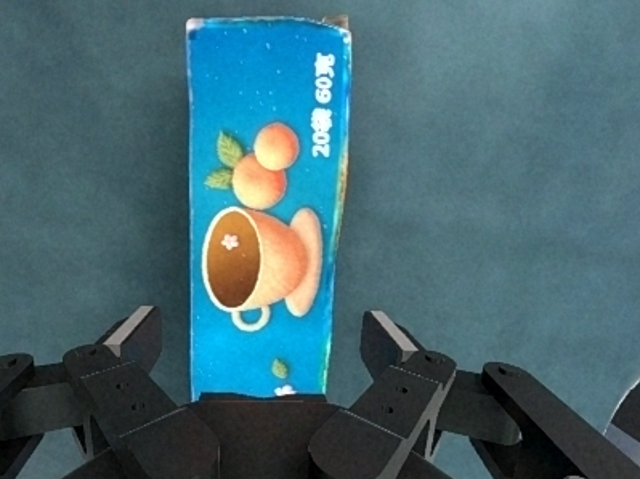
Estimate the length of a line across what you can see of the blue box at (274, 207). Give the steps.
Physical span ≈ 5.1 cm
Edges: (189, 209), (343, 207)
Apparent span = √((343 − 189)² + (209 − 207)²) = 154 px
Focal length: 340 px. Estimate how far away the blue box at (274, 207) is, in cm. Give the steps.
Distance = focal length × physical span ÷ apparent span = 340 × 5.1 ÷ 154 = 11.3 cm
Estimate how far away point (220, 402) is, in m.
0.078
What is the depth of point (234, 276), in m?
0.120
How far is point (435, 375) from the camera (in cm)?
9.1
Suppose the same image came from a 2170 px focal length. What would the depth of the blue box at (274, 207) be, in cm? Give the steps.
Distance = focal length × physical span ÷ apparent span = 2170 × 5.1 ÷ 154 = 71.9 cm
